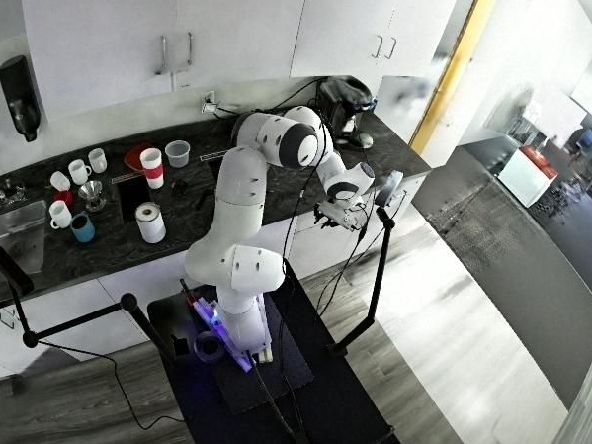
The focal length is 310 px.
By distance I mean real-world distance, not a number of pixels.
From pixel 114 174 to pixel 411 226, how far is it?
2267 mm

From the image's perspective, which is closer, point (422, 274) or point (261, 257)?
point (261, 257)

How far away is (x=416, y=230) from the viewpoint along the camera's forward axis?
2.501 meters

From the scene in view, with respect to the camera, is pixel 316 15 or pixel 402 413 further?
pixel 402 413

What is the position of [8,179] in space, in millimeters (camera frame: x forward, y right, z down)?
(995, -1383, -179)

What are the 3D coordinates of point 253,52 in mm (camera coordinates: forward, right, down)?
(930, -155, -575)

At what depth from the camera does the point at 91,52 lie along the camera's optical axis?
0.652 m

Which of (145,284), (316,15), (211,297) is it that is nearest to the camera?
(316,15)

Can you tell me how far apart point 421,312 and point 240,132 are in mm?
1891

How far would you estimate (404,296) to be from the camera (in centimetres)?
207.4

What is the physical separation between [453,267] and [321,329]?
1725 millimetres

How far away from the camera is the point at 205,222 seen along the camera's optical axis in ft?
3.805

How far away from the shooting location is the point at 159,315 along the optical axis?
1.021 meters

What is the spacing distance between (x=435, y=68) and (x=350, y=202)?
156.0 centimetres

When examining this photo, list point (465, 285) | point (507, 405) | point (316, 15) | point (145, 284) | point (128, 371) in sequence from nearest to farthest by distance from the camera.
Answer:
point (316, 15) → point (145, 284) → point (128, 371) → point (507, 405) → point (465, 285)

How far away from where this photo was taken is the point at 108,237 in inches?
40.57

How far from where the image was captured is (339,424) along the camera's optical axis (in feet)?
2.824

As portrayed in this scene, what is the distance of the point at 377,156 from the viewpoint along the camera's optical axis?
1616 mm

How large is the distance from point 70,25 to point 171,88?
0.407 metres

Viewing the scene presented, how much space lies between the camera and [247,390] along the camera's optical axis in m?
0.895

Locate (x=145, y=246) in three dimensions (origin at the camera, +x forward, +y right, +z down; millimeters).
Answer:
(1043, -559, 95)

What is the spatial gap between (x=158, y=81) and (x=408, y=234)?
86.87 inches

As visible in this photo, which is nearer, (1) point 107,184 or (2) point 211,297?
(2) point 211,297
